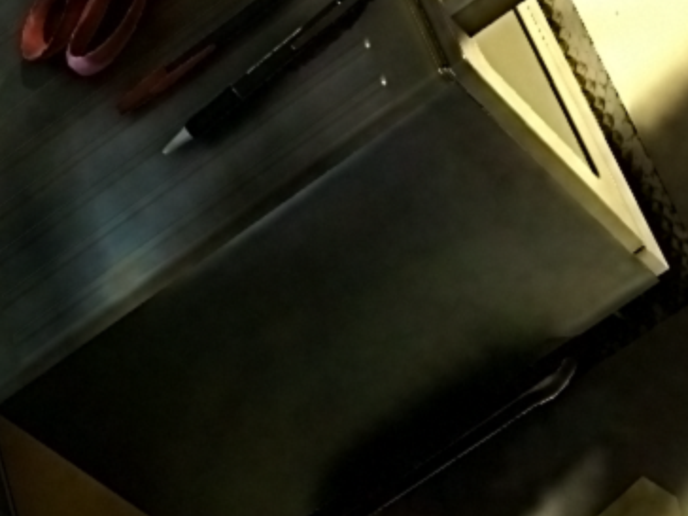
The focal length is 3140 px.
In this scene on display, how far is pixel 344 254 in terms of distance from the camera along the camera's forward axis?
160.9cm

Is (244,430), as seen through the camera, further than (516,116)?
Yes

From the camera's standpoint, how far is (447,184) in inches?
62.75

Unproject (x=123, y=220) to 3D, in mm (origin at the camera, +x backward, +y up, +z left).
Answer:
(-1615, 19, 113)

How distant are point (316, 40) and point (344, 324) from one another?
15.4 centimetres

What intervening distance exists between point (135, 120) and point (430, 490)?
0.280 meters

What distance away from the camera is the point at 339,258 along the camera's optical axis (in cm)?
161.0

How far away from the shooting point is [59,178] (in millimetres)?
1658

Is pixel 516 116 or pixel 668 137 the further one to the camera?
pixel 668 137

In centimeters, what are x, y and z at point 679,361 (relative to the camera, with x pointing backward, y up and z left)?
(-170.3, -5.6, -18.2)

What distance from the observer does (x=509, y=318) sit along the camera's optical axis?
168.2cm

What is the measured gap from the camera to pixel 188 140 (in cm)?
161.2

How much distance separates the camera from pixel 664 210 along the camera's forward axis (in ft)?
5.759

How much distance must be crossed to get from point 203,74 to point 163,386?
0.164 meters

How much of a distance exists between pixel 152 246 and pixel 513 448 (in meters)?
0.264

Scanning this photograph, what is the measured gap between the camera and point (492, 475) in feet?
5.701
